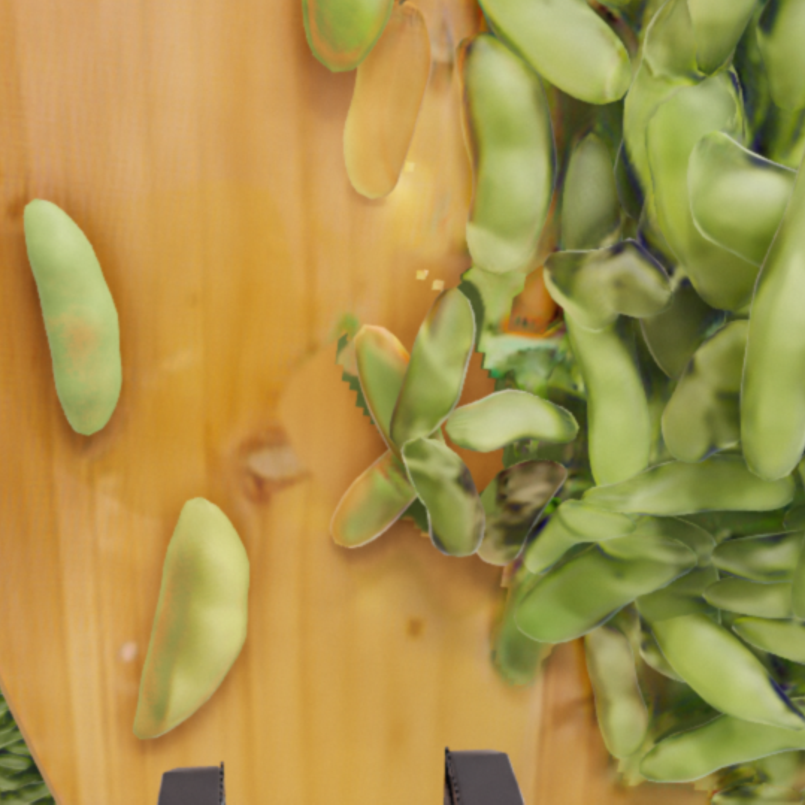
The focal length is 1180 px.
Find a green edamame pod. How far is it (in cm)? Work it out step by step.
Pixel: (185, 632)
Opposite edges: (155, 615), (246, 633)
Size in pixels = √((246 − 155)² + (633 − 615)²) = 93 px
Actual size ≈ 1.8 cm
Depth = focal length × actual size ÷ size in pixels = 1180 × 1.8 ÷ 93 = 22.8 cm
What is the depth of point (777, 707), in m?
0.214
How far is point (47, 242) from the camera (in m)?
0.203
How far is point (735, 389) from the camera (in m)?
0.181
